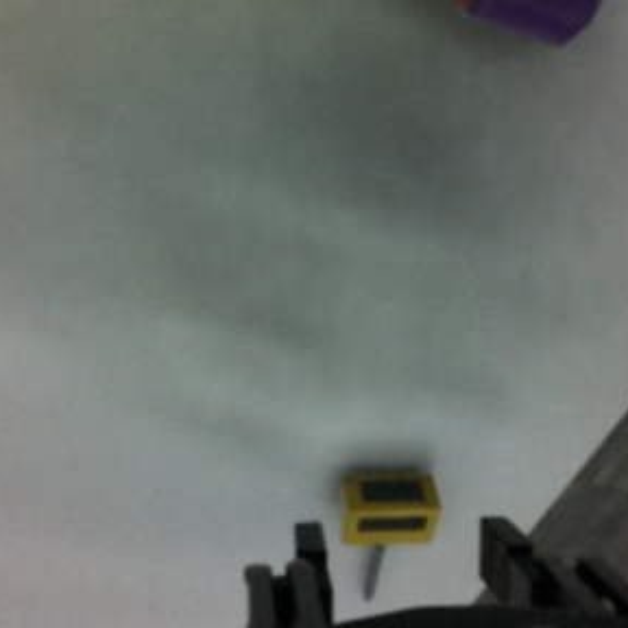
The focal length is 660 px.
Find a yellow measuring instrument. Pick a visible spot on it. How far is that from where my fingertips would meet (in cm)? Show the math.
Where the fingertips would meet: pixel (403, 555), depth ≈ 19.0 cm
Yellow measuring instrument: pixel (397, 511), depth ≈ 20.9 cm
Ahead = object depth − fingertip depth = 20.9 − 19.0 = 1.9 cm
Right of the fingertips ≈ 0.2 cm
Down from the fingertips ≈ -0.7 cm
Distance = √(ahead² + right² + down²) = √(1.9² + 0.2² + (-0.7)²) = 2.0 cm
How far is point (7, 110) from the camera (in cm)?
15.0
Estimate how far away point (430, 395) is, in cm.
20.4
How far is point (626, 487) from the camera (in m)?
1.359
